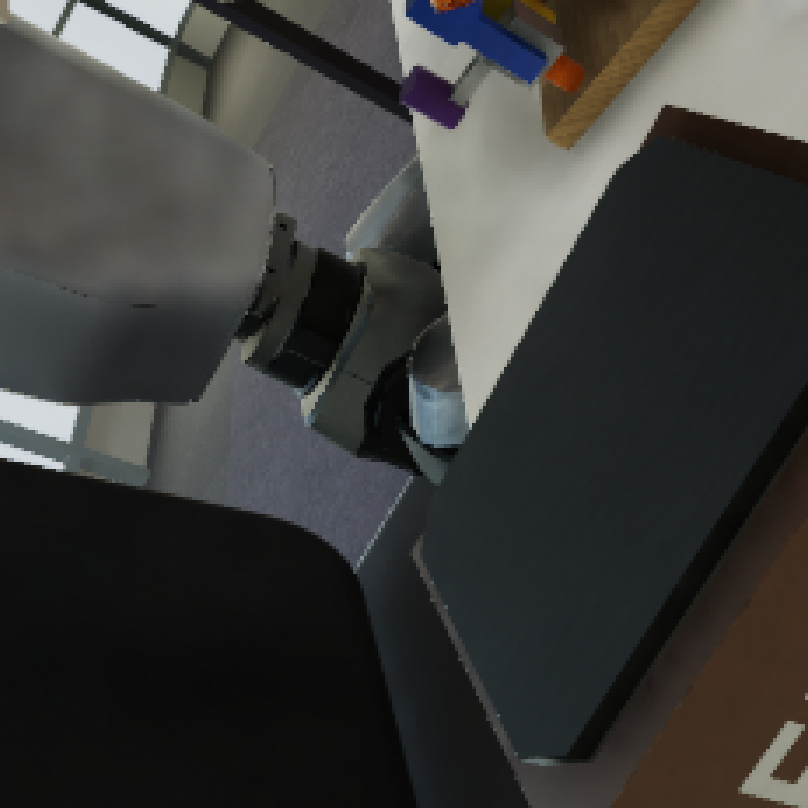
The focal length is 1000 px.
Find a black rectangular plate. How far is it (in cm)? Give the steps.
Position in the image: (627, 498)
Edge pixels: (473, 667), (793, 178)
Apparent size = sqrt((793 - 473)^2 + (667 - 178)^2) = 584 px
Physical size ≈ 11.2 cm
Distance from the camera = focal length * physical size / apparent size = 1000 * 11.2 / 584 = 19.2 cm
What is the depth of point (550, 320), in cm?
23.0
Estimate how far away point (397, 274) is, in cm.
61.4
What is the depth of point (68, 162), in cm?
49.4
